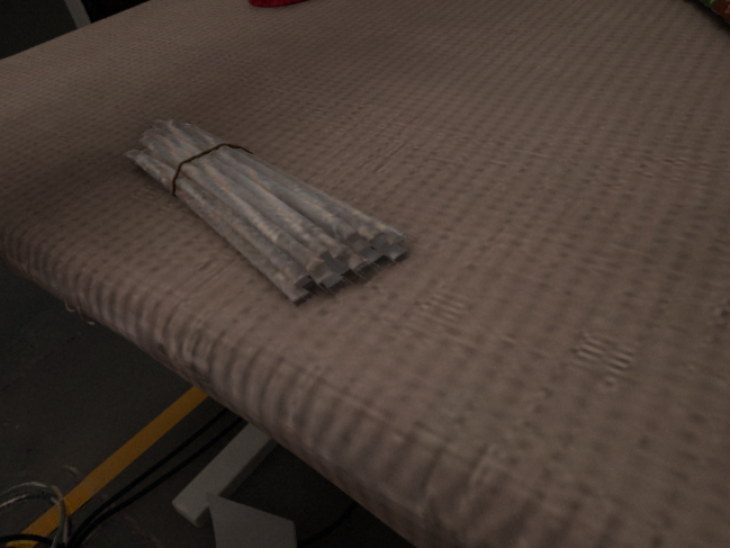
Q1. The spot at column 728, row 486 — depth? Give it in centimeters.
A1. 17.8

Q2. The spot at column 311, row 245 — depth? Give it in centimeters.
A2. 27.9

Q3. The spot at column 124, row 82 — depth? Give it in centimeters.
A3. 55.9

